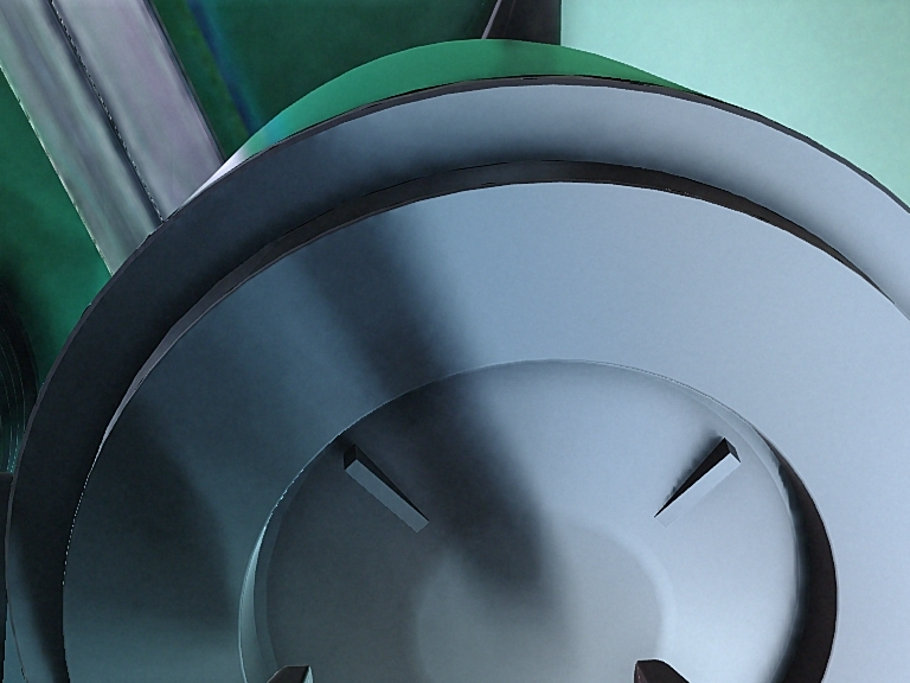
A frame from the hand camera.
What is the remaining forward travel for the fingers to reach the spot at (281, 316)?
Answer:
1.2 cm.
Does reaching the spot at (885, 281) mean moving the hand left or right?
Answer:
Pretty sure it's right.
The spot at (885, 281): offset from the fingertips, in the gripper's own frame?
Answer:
The fingertips will meet the spot at (885, 281) after a gripper-frame move of 4.6 cm right, 4.0 cm up and 2.2 cm forward.
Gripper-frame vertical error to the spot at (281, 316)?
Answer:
The gripper's vertical error to the spot at (281, 316), expressed in its own frame, is 4.0 cm up.
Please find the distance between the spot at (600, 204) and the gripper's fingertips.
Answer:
The fingertips are 5.5 cm from the spot at (600, 204).
